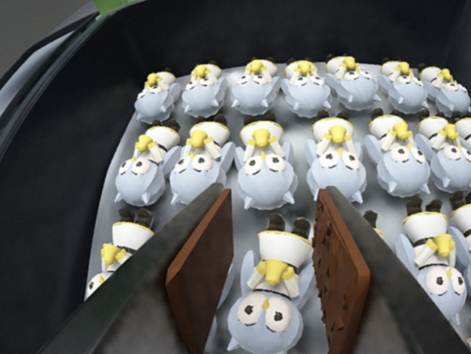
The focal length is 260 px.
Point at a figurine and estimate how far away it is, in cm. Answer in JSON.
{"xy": [273, 327], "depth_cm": 8.3}
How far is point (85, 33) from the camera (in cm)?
12.1
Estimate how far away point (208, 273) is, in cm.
5.6
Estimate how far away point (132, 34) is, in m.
0.158
